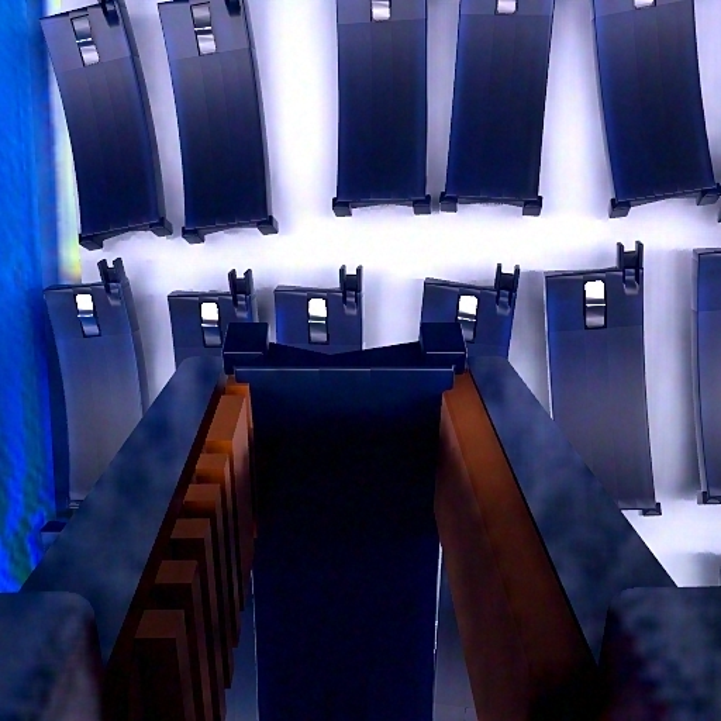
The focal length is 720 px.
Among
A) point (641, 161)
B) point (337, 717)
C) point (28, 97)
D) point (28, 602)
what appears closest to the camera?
point (28, 602)

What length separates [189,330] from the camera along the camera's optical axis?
16.3 centimetres

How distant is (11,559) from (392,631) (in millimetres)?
123

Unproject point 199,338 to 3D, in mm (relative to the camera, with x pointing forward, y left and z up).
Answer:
(163, 36, 5)

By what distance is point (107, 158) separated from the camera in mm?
166

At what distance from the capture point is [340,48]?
15.6 cm

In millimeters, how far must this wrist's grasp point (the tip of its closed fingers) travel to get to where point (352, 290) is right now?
86

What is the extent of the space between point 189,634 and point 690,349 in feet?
0.461

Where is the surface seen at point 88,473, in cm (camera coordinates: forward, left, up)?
(16.9, 6.4, -2.7)

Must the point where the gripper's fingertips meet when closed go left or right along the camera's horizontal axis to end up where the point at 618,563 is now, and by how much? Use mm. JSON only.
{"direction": "right", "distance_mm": 16}

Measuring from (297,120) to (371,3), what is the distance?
2.9 cm

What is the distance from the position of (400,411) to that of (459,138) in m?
0.103

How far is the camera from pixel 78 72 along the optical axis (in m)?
0.165

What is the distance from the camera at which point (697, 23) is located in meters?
0.151

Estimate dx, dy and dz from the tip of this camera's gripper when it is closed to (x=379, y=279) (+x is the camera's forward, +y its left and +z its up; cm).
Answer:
(9.1, -0.6, 2.5)

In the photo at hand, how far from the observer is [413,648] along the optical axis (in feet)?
0.255

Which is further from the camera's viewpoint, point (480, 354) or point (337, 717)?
point (480, 354)

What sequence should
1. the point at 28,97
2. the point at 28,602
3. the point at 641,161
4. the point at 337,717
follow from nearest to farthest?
1. the point at 28,602
2. the point at 337,717
3. the point at 641,161
4. the point at 28,97

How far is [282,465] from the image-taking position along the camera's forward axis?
0.069 m

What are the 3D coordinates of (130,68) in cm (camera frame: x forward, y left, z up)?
(16.3, 5.2, 6.6)

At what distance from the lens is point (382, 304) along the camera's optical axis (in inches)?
6.45

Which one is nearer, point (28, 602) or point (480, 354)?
point (28, 602)

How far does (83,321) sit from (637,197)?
0.406ft

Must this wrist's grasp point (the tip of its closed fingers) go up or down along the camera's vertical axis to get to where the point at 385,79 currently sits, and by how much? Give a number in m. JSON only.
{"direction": "up", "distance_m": 0.068}

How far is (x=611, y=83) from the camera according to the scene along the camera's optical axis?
5.85 inches
